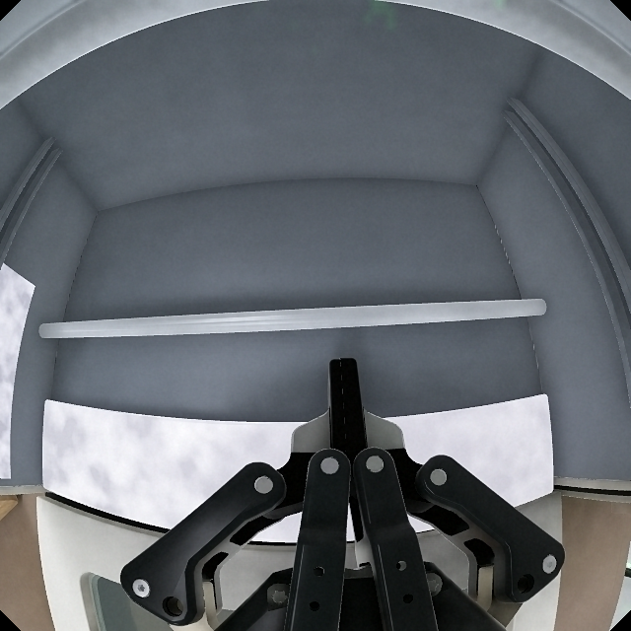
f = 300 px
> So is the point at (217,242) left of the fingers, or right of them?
Left
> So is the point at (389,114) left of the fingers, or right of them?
Right
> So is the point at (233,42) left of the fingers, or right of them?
Left
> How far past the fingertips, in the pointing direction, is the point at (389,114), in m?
0.089 meters
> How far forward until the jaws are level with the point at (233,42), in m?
0.066 meters
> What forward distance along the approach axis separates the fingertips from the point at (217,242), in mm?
67 millimeters
